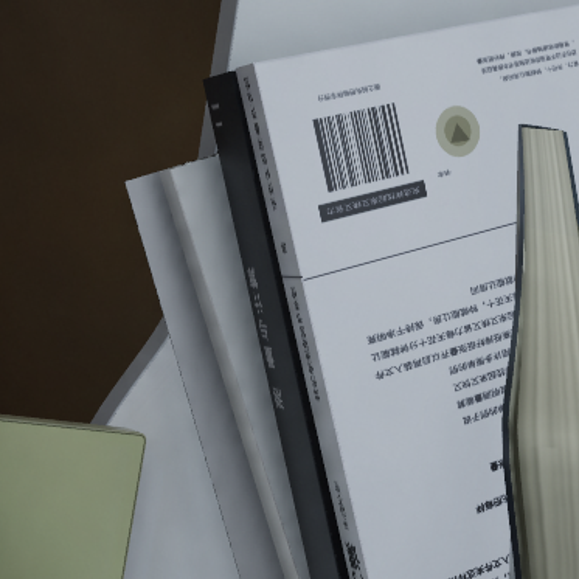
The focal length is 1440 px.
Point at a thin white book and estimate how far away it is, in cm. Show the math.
Location: (244, 481)
Edge pixels: (198, 436), (274, 415)
Apparent size = √((274 - 198)² + (436 - 415)²) = 79 px
Physical size ≈ 2.5 cm
Distance from the camera = focal length · physical size / apparent size = 1440 · 2.5 / 79 = 45.6 cm
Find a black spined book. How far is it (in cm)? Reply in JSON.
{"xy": [306, 471], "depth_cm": 44.4}
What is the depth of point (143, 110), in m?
1.17
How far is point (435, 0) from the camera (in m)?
0.50
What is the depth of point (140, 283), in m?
1.17
